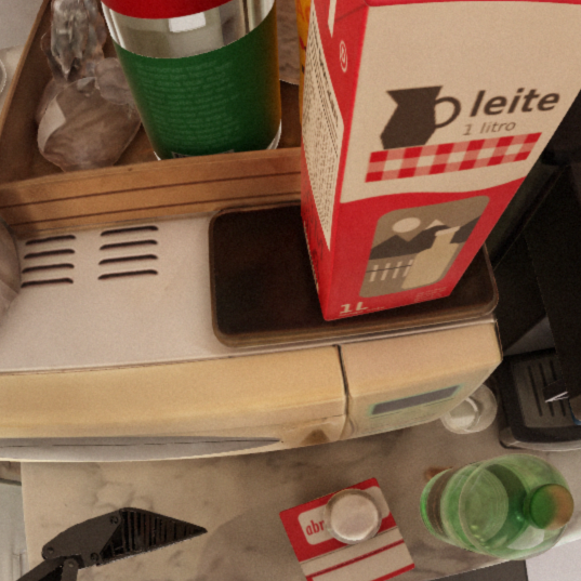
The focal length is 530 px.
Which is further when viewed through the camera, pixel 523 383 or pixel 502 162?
pixel 523 383

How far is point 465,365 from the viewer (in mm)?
279

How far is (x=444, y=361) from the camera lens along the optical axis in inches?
10.99

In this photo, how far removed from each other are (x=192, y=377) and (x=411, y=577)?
358 millimetres

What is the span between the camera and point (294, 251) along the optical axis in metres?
0.29

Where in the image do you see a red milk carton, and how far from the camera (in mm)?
(409, 78), 121 mm

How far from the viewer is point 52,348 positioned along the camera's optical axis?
0.949ft

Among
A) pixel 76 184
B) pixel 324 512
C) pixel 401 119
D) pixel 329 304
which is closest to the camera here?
pixel 401 119

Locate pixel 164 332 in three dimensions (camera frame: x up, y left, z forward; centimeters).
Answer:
(-2.4, 7.0, 29.0)

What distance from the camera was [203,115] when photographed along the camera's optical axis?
0.25 metres

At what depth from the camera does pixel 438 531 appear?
42.4cm

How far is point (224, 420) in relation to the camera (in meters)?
0.29

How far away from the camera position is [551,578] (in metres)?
1.14

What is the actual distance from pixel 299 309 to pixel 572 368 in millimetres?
222

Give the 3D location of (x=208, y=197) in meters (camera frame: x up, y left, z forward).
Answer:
(0.052, 0.048, 0.301)

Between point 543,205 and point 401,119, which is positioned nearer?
point 401,119

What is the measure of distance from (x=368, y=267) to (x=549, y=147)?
0.683ft

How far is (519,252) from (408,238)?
0.28 metres
